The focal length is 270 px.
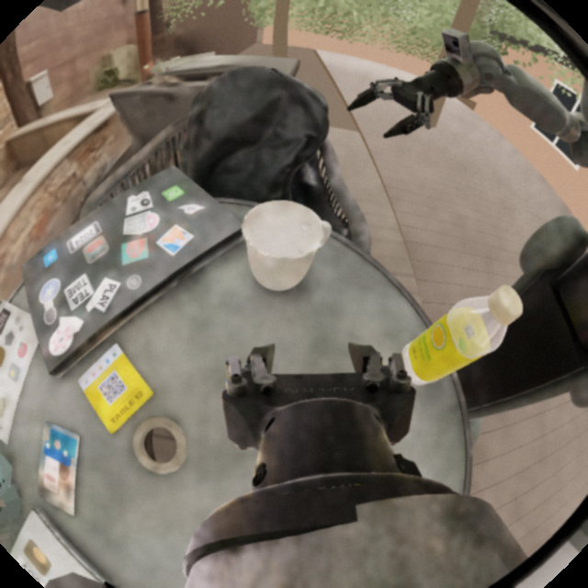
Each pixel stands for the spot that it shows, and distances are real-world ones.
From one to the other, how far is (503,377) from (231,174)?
27.55 inches

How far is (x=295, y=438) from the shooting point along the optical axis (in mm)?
68

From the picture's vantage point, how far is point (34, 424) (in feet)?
0.679

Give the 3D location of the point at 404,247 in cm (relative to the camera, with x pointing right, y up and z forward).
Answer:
(67.9, 28.5, 151.7)

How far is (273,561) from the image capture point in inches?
0.91

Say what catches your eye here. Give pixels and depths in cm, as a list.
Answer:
- black laptop [95,269]: 31.5 cm
- blue card [62,466]: 19.1 cm
- white mug [285,240]: 36.9 cm
- yellow card [115,403]: 25.3 cm
- chair [120,175]: 50.8 cm

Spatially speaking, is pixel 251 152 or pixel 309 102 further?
pixel 251 152

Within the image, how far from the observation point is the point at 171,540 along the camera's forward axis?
181 millimetres

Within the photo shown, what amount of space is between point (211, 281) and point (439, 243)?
1694 millimetres

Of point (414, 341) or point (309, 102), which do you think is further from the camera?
point (309, 102)

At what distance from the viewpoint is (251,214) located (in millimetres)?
305

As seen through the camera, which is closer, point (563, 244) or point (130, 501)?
point (130, 501)

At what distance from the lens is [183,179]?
0.428 m

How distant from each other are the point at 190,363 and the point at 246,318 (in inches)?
3.64

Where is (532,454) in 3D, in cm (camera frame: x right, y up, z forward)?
(136.9, -92.1, 87.9)

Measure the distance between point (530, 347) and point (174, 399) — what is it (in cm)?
51.9

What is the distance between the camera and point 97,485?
0.640ft

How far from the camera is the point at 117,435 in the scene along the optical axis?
23.5 cm
